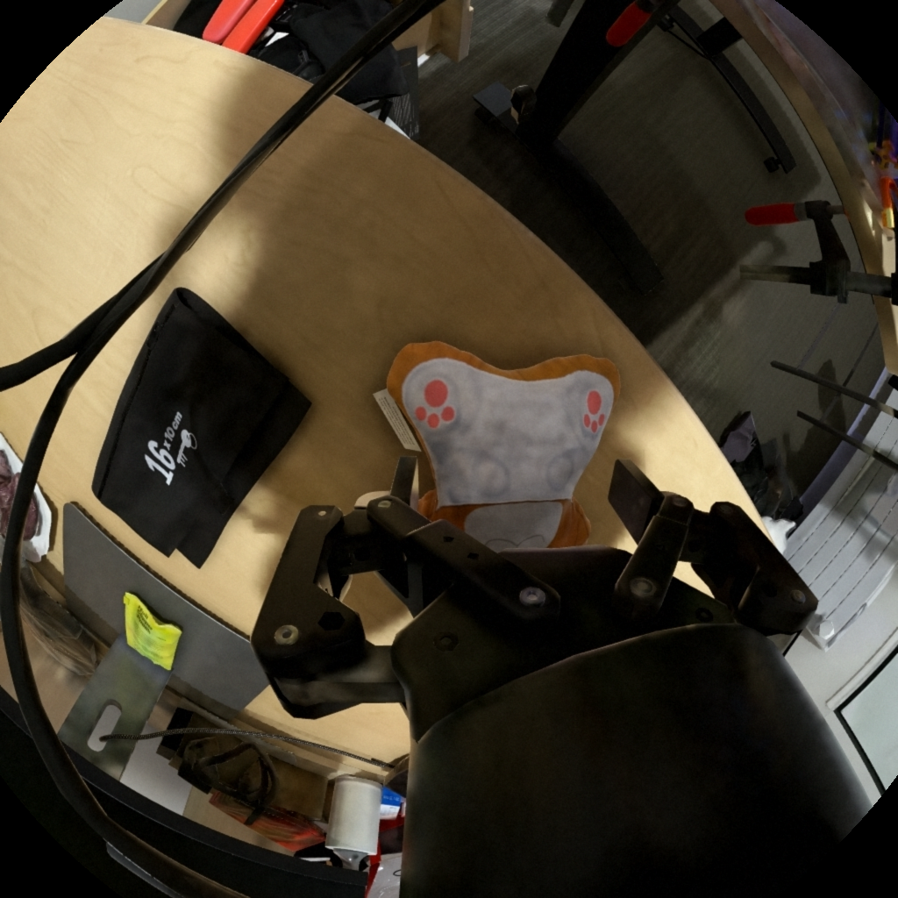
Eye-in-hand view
**Question:** What forward advance puts the fingertips level with the black pouch located at (210, 449)?
**Answer:** Roughly 1.1 centimeters

**Question:** In the image, to point at the point at (133, 345), up or down for the end effector?
**Answer:** Up

**Question:** Sideways, where's the point at (36, 408) compared to the fingertips?
**Answer:** 37.0 centimeters to the left

**Question:** Is the target, the black pouch located at (210, 449), left or right of where the fingers are?
**Answer:** Left

**Question:** Would moving the gripper 5.8 centimeters in its pointing direction leave it still before the point at (36, 408)?
**Answer:** No

**Question:** Determine if the point at (133, 345) is positioned left of the end effector.
**Answer:** Yes

**Question:** Find the distance between the point at (133, 345) and the camera.
**Answer:** Roughly 17.2 centimeters

**Question:** Give the fingertip-relative position of the point at (171, 424), gripper frame.
**Answer:** 18.9 centimeters to the left, 1.8 centimeters up and 1.4 centimeters forward

